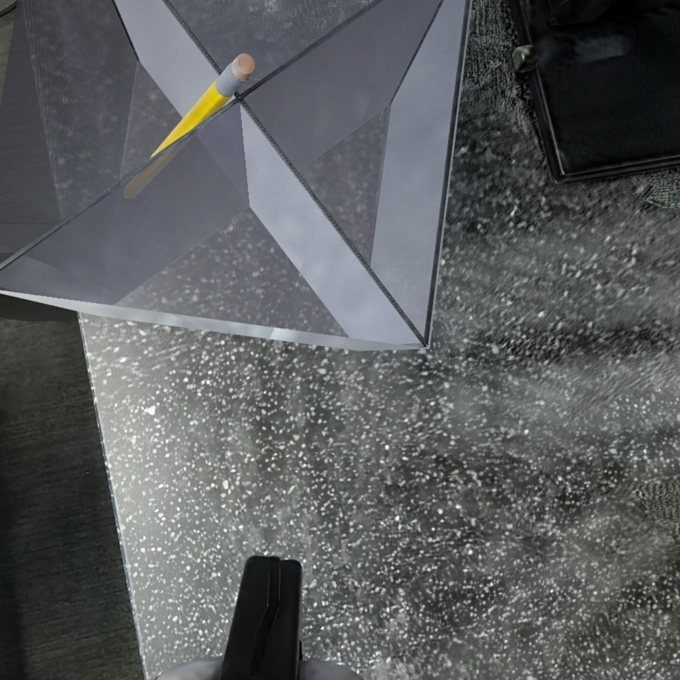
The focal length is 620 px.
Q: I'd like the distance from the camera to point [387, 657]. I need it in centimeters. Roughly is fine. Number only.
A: 36
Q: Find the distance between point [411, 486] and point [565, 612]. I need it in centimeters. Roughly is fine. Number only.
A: 12
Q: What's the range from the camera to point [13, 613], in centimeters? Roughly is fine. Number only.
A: 115
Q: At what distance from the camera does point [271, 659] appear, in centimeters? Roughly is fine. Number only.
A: 10
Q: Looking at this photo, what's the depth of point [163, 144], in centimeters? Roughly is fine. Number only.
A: 26
